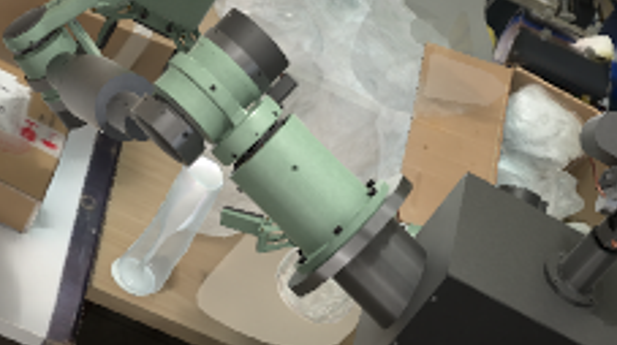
Could you work out the distance between the point at <123, 61> and the point at <414, 278>, in m?
Answer: approximately 0.80 m
Distance, the point at <93, 52> to the point at <42, 297>, in m?
Answer: approximately 0.33 m
What's the distance to the point at <123, 61> from the camera position, in m?
Answer: approximately 3.11 m
I want the one farther from the camera, the point at <88, 286> or the point at <414, 278>.
Answer: the point at <88, 286>
What distance separates the point at <452, 332> from the camera, in m?
Answer: approximately 2.40 m
For this image, determine the depth of the point at <120, 324>. (in m)
Answer: approximately 4.16 m
